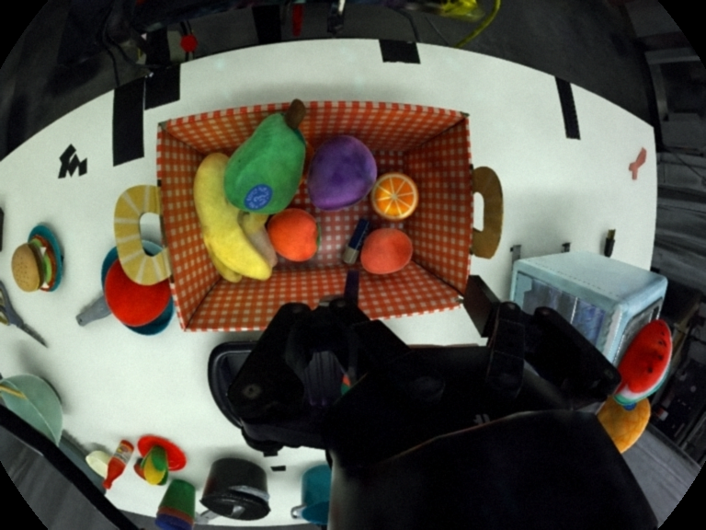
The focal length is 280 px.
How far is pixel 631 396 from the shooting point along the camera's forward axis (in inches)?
6.59

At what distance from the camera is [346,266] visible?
0.310 m

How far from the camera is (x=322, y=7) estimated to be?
818 millimetres

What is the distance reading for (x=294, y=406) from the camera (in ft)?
0.228

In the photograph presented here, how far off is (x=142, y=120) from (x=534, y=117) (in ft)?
1.769

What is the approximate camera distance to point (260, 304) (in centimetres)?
24.3

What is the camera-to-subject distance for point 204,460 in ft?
1.200

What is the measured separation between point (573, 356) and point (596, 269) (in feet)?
0.970

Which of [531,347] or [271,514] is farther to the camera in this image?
[271,514]

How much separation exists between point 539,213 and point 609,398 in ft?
0.976

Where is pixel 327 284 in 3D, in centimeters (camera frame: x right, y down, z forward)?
(-2.5, 2.0, 27.6)

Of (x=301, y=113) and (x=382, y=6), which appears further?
(x=382, y=6)

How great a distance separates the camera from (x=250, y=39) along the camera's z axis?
2.652 ft

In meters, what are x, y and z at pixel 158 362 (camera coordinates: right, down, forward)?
(-0.273, 0.138, 0.308)

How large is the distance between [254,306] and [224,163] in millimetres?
132

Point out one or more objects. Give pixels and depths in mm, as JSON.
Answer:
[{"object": "purple plush fruit", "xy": [333, 169], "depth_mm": 218}, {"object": "plush watermelon slice", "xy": [647, 356], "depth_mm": 175}, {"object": "green plush fruit", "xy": [277, 138], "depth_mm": 164}]

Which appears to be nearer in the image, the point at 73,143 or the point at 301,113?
the point at 301,113

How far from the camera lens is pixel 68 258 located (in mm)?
244
